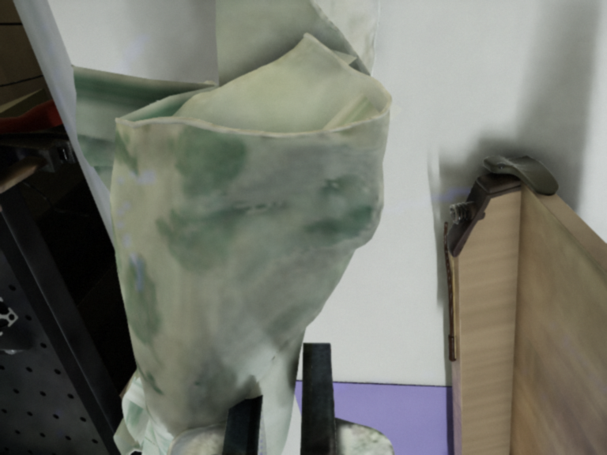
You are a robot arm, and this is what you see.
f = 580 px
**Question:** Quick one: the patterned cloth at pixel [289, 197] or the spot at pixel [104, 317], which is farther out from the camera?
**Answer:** the spot at pixel [104, 317]

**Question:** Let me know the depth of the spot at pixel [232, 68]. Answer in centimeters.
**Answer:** 12.6 cm

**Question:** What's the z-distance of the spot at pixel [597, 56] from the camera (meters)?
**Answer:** 0.278 m

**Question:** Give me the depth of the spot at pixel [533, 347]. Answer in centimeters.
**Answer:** 32.1 cm

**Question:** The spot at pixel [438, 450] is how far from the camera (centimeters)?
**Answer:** 46.5 cm

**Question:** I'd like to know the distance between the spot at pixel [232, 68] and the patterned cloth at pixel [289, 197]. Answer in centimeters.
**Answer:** 4.7 cm

